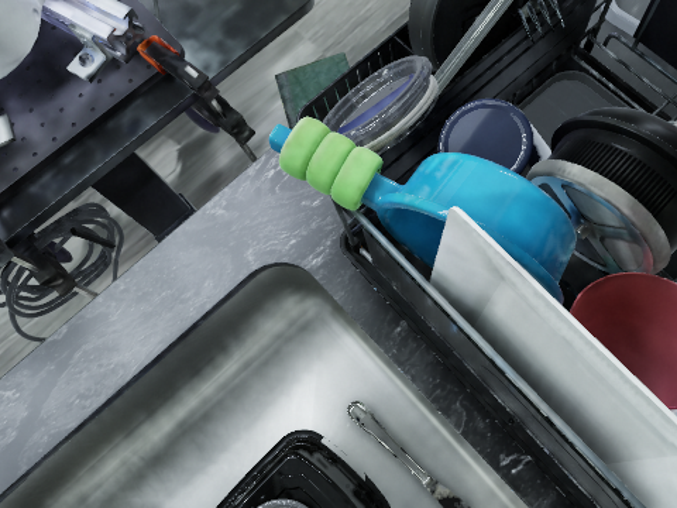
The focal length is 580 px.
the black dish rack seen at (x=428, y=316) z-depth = 40 centimetres
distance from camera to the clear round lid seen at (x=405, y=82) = 37 centimetres
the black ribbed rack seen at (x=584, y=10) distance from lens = 43 centimetres
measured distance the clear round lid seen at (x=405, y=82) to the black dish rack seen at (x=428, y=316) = 16 centimetres
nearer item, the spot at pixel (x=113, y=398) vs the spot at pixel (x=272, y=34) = the spot at pixel (x=113, y=398)
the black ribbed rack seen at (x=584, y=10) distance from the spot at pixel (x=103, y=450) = 62 centimetres
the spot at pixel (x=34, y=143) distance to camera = 63 centimetres
